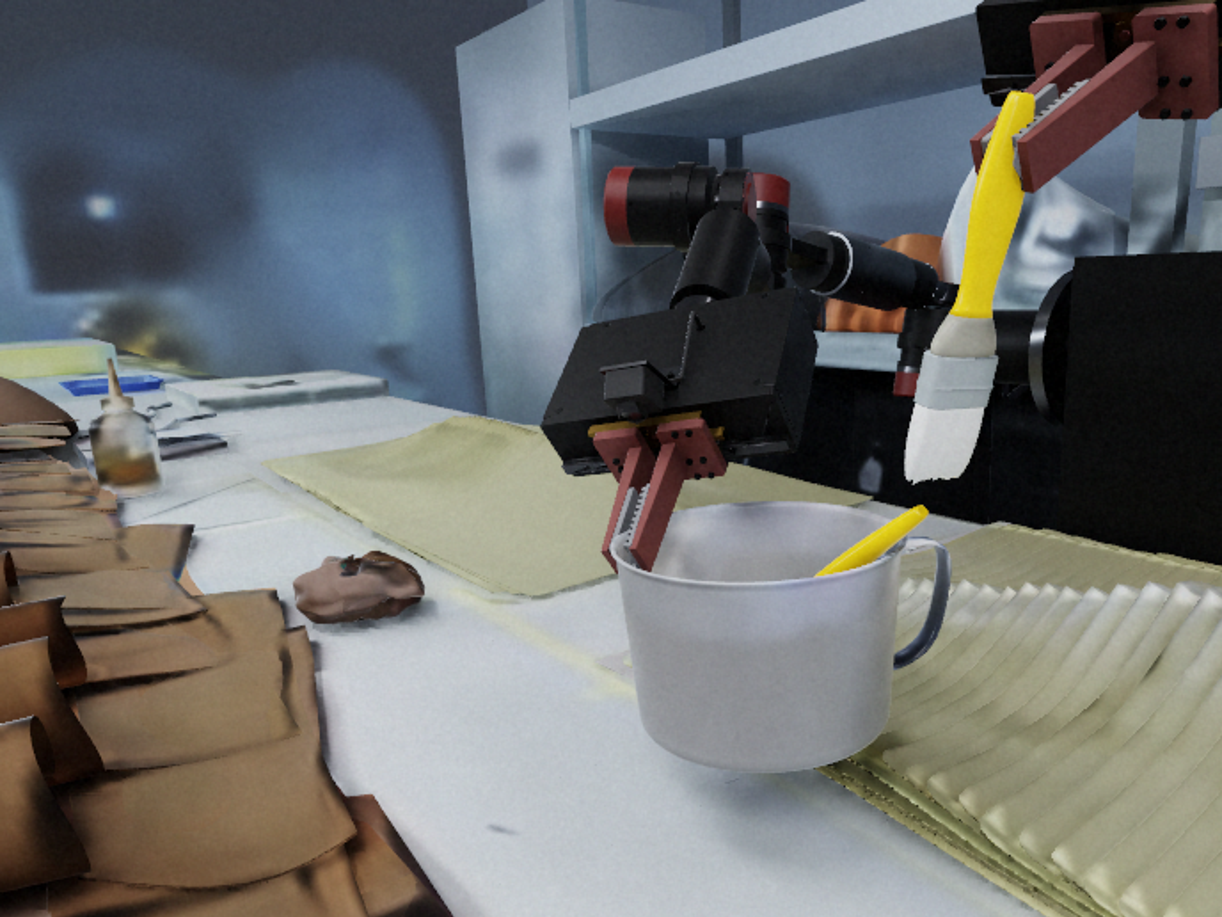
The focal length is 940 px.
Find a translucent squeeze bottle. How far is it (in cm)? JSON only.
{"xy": [123, 450], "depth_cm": 127.7}
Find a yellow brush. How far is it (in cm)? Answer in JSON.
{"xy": [995, 199], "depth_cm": 32.8}
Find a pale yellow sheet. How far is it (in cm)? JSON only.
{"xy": [352, 487], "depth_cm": 123.6}
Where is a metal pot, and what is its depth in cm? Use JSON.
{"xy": [793, 654], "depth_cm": 39.5}
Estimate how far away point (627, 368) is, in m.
0.478
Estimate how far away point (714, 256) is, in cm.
58.0
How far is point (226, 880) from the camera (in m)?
0.423
